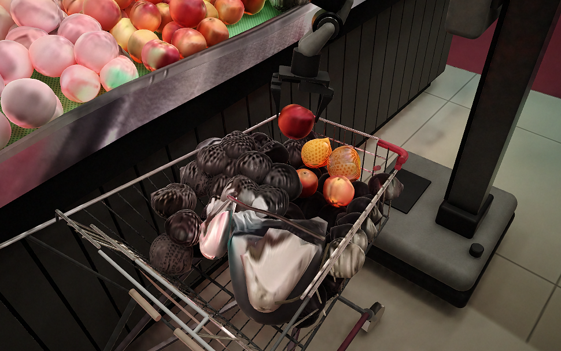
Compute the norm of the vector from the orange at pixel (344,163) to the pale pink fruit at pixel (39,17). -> 74.4 cm
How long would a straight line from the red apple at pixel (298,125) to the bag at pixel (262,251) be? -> 26.4 cm
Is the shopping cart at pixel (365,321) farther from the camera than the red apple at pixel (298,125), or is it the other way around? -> the shopping cart
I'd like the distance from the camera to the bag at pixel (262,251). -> 85.9 cm
